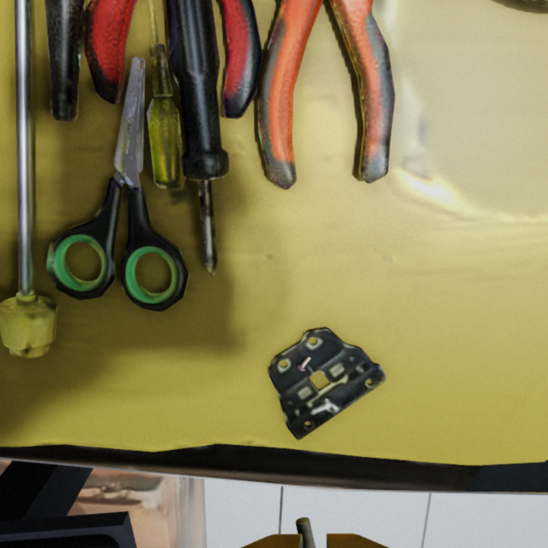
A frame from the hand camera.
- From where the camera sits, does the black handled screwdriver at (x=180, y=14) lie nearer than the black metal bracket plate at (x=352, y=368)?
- Yes
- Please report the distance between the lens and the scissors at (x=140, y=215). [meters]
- Roughly 0.279 m from the viewpoint.
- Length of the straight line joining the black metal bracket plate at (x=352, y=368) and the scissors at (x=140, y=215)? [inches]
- Close to 5.5 in.
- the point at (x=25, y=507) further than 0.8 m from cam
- No
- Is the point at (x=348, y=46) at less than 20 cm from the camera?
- No
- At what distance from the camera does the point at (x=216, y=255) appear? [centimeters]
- Estimated at 28.1 cm.
